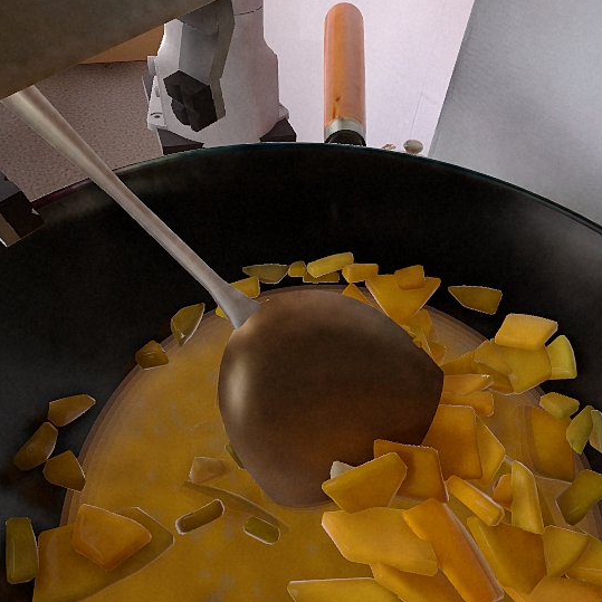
**What's the range from the camera to the spot at x=200, y=173, in cm?**
approx. 25.8 cm

**What's the range from the camera to the pumpkin slice seen at x=107, y=547, in cm?**
approx. 16.3 cm

**What's the range from the camera to the spatula seen at x=295, y=379, in cm?**
approx. 18.4 cm

**What's the range from the camera to the spot at x=279, y=484, in cm?**
approx. 19.1 cm

**What's the range from the camera to the spot at x=88, y=295, in cm?**
approx. 23.2 cm

**What's the range from the camera to the spot at x=500, y=229, in cm?**
approx. 25.9 cm

**Tell me the distance from the camera to the spot at x=524, y=517. Answer in cm.**
approx. 17.9 cm

